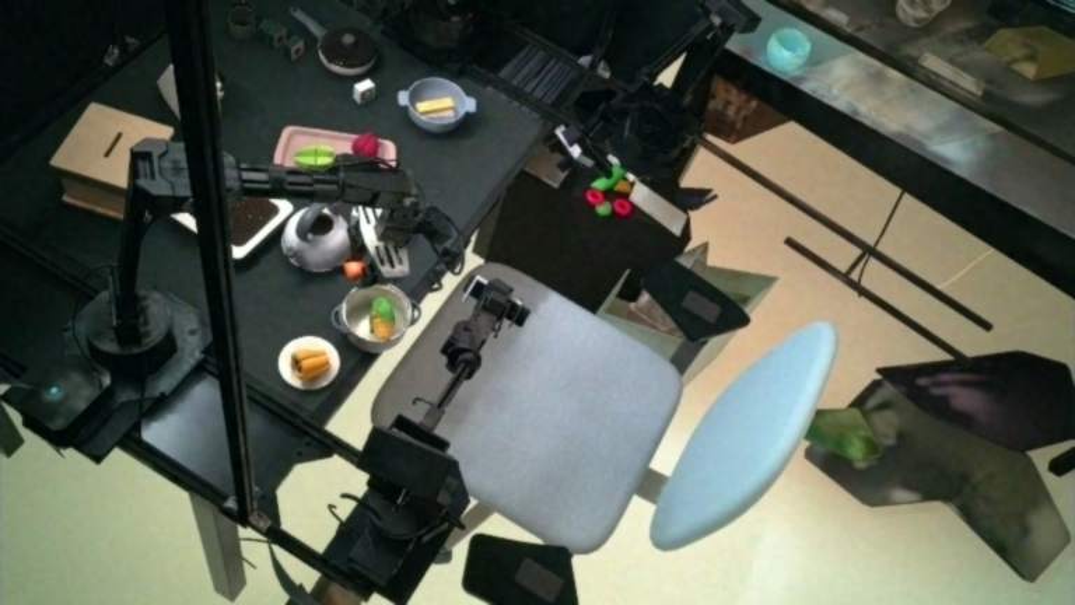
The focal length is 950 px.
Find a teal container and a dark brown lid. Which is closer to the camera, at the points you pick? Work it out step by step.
Teal container: pixel (790, 52), depth ≈ 218.6 cm
Dark brown lid: pixel (339, 48), depth ≈ 192.0 cm
Depths: 192.0 < 218.6
Answer: dark brown lid
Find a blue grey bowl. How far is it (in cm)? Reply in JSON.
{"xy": [438, 88], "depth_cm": 194.2}
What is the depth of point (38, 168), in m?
1.68
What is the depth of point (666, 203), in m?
2.14
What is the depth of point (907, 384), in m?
2.70
